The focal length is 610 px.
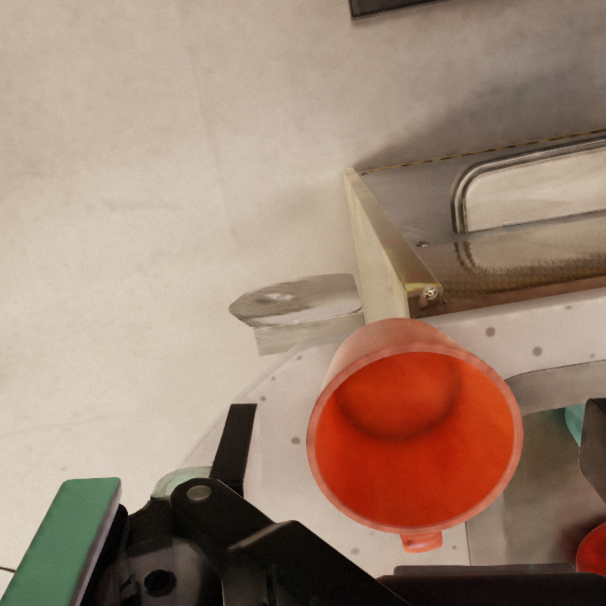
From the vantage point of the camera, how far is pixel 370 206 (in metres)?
0.40

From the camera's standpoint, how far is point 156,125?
0.72 m

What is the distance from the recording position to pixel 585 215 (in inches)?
12.29

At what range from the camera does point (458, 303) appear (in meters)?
0.20

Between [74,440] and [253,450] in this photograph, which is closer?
[253,450]

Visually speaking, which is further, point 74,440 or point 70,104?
point 74,440

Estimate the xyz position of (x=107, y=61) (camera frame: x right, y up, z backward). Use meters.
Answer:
(-0.222, 0.275, -0.702)

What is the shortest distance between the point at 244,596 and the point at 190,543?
17 millimetres

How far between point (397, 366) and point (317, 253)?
570 millimetres

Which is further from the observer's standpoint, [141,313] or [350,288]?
[141,313]

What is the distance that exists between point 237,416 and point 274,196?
2.023ft

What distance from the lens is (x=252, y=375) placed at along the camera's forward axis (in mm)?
812

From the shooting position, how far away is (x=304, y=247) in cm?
76.0

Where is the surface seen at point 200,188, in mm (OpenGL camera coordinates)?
(-124, 139, -741)

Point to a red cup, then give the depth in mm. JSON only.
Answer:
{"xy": [422, 446], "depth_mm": 199}

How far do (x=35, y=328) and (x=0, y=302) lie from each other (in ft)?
0.17

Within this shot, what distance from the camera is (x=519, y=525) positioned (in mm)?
295

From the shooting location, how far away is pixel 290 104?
711 millimetres
